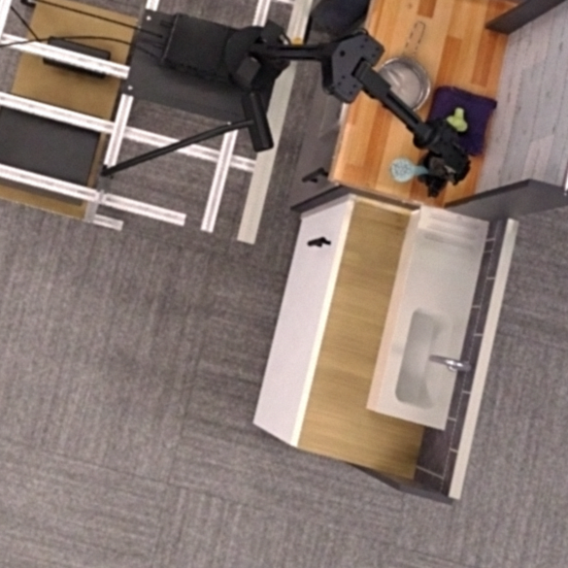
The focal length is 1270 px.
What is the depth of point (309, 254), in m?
2.600
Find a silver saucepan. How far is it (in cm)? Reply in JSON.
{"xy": [399, 72], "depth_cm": 227.2}
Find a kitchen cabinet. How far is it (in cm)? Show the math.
Position in the image: (286, 346)
Edges: (274, 435), (328, 208)
Span in the image = sqrt((328 - 274)^2 + (435 - 208)^2) = 233 px
True span: about 45.4 cm
Distance from the camera = focal length * true span / span in the image = 1270 * 45.4 / 233 = 247.5 cm
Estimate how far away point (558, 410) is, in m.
2.781
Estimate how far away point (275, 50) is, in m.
2.057
